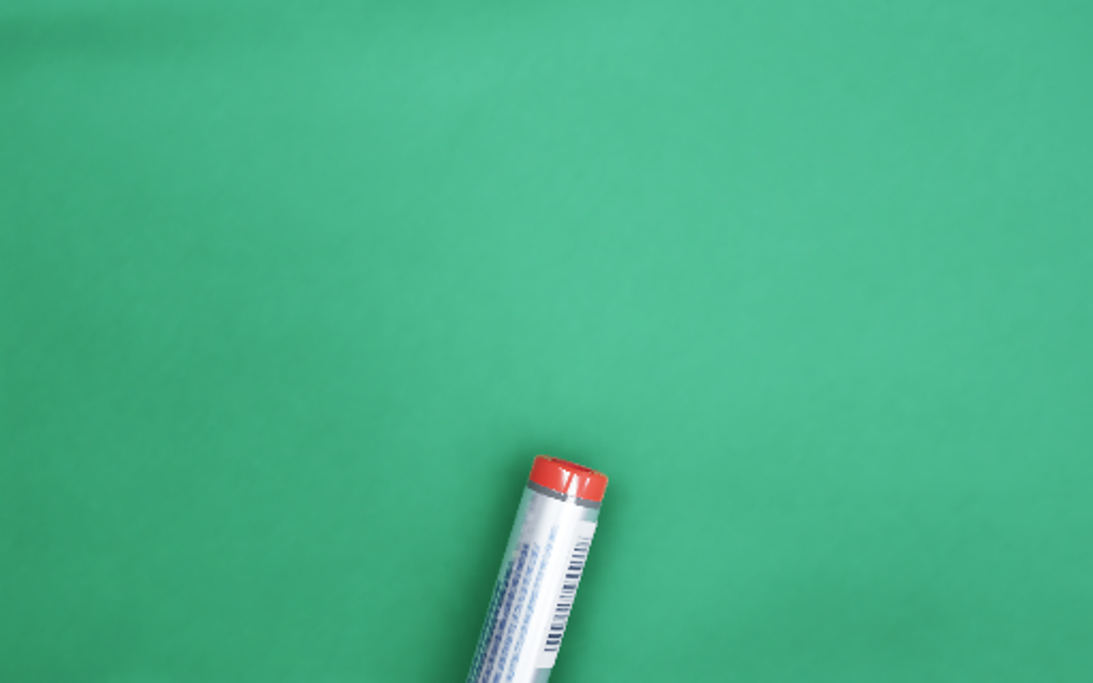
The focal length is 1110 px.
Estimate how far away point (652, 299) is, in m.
0.253
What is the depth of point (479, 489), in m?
0.254
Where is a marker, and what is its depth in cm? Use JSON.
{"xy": [524, 573], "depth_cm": 23.6}
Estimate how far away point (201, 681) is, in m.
0.258
